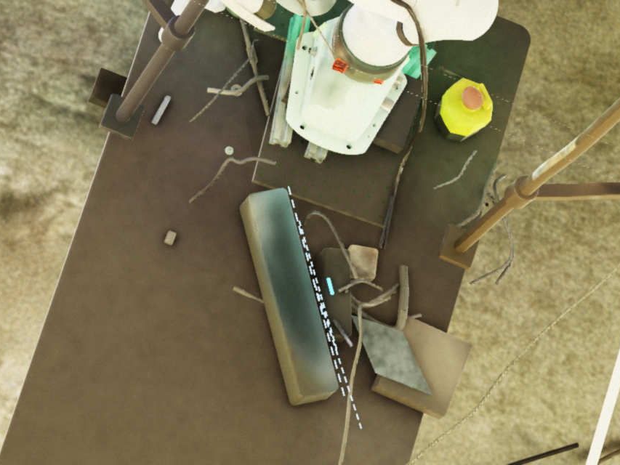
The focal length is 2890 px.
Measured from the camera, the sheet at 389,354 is 4.51 m away.
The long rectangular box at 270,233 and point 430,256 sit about 0.29 m from each other.
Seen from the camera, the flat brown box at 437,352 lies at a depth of 4.54 m.
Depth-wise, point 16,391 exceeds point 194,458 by 0.72 m.
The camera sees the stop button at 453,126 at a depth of 4.63 m.
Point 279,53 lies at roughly 4.64 m from the camera.
